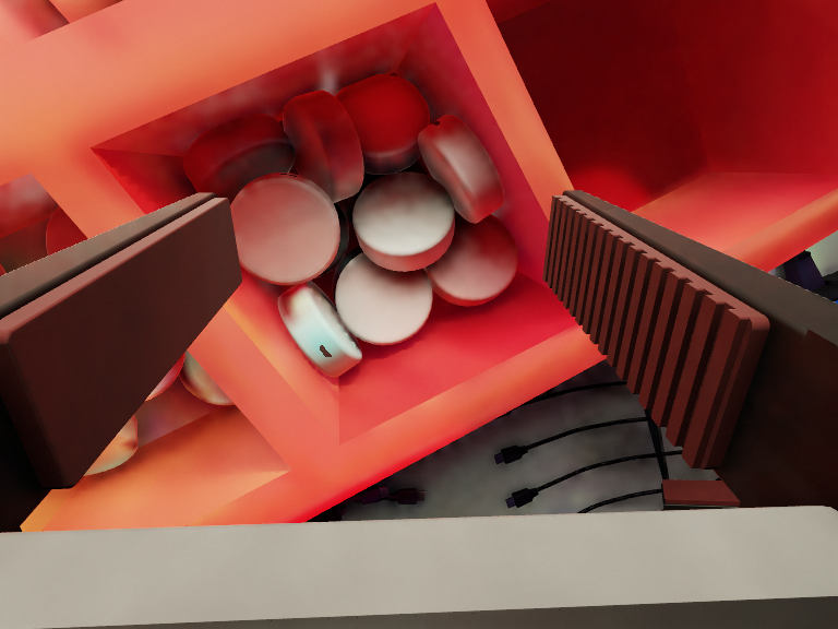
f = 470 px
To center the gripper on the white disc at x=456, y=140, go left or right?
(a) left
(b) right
b

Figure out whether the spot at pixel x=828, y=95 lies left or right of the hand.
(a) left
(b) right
b

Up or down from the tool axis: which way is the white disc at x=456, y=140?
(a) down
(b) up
b

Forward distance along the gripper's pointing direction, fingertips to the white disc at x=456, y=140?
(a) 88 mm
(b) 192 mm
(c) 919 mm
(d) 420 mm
a

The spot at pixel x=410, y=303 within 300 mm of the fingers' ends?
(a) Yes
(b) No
a

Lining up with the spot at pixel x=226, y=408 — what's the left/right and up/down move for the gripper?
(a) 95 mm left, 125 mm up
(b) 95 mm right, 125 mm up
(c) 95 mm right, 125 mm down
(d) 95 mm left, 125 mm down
d

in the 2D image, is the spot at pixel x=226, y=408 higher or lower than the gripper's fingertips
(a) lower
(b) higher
a

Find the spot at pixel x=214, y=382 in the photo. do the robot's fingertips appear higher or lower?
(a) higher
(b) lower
a

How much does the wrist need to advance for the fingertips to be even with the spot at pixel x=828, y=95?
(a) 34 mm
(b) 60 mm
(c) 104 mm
c

